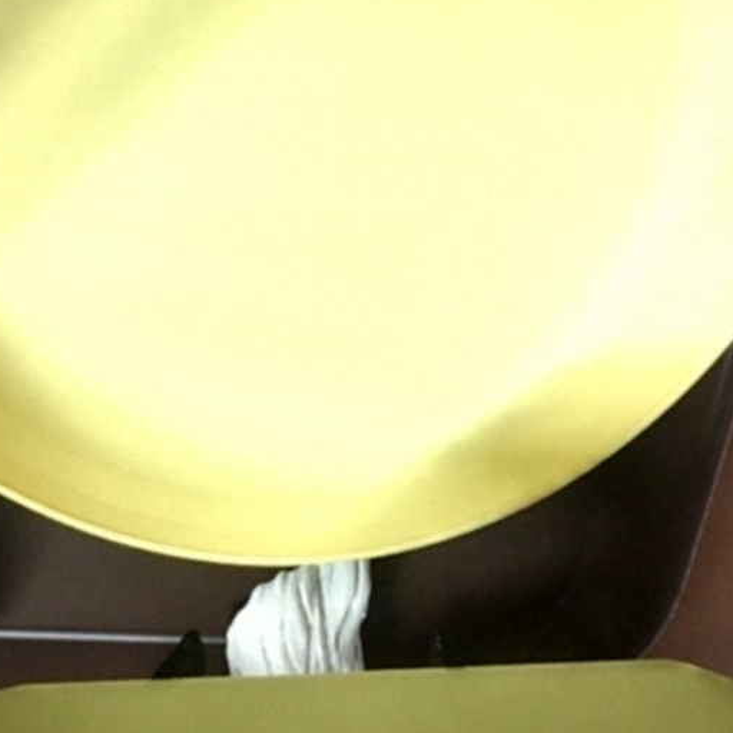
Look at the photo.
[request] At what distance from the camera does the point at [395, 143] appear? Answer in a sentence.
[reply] The depth of the point at [395, 143] is 0.078 m.
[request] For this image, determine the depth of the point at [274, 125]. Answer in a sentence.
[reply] In camera coordinates, the point at [274, 125] has a depth of 0.076 m.
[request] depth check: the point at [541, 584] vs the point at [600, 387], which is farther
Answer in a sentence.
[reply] In terms of distance to the camera, between the point at [541, 584] and the point at [600, 387] the larger belongs to the point at [541, 584].
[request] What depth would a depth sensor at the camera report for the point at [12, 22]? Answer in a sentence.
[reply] The point at [12, 22] sits 0.067 m from the camera.
